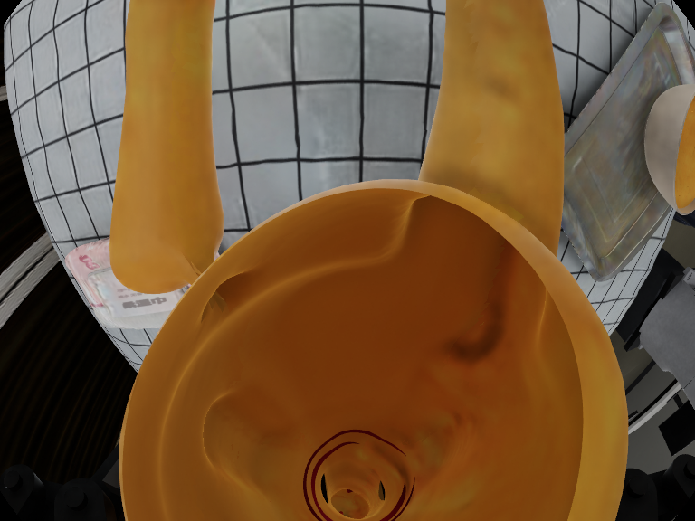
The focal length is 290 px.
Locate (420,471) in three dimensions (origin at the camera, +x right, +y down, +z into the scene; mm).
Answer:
(27, 78, 84)

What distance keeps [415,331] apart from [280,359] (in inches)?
1.36

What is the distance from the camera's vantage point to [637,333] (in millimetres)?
303

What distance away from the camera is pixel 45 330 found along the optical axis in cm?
28.1

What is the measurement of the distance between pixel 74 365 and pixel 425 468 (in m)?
0.628

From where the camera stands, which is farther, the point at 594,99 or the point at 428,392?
the point at 594,99

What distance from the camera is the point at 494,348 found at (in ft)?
0.207

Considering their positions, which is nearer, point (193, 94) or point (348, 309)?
point (193, 94)

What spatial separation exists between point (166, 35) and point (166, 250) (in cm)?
2.9

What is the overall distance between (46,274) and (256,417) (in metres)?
0.528

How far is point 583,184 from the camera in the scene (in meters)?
0.167

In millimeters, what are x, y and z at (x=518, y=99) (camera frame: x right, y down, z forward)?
(23, -22, 30)

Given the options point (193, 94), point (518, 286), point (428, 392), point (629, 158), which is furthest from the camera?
point (629, 158)

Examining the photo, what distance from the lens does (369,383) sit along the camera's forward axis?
83 millimetres

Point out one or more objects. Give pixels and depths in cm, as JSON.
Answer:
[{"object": "bowl", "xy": [652, 145], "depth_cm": 11.8}]

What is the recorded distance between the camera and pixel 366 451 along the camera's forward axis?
10.2cm

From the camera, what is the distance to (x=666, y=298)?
0.248 metres

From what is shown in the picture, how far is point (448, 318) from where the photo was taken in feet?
0.221
